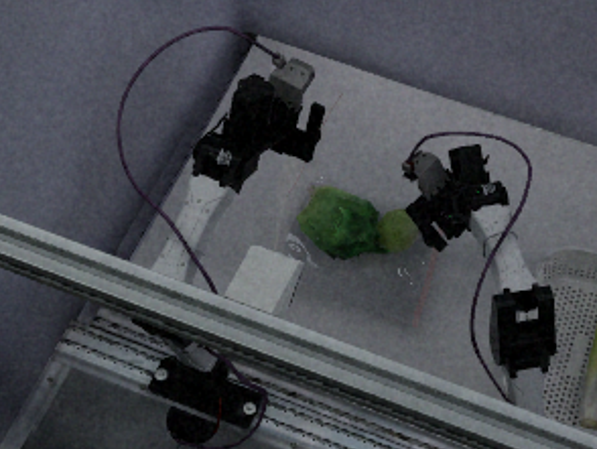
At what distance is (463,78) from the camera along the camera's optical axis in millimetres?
2397

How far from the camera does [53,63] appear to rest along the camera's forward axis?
1.816 metres

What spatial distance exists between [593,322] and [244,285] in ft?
4.003

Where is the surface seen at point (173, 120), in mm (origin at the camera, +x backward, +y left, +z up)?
(-2361, 249, 207)

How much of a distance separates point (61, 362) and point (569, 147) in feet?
3.574

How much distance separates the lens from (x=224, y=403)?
2101 millimetres

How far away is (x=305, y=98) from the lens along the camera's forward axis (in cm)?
245.8

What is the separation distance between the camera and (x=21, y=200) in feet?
6.125

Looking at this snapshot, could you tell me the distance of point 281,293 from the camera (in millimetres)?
1111

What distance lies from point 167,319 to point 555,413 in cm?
115.8

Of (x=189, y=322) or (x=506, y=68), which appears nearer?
(x=189, y=322)

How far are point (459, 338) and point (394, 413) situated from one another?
1112mm

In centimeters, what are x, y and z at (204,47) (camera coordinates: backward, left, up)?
(-238.2, 19.0, 35.6)

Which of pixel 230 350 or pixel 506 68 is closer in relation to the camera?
pixel 230 350

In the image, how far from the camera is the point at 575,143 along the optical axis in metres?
2.379

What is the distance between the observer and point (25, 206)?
74.28 inches

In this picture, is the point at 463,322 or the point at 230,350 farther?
the point at 463,322

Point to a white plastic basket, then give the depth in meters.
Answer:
(559, 283), 2.214 meters

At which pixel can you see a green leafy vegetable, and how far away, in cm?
[334,216], 220.3 cm
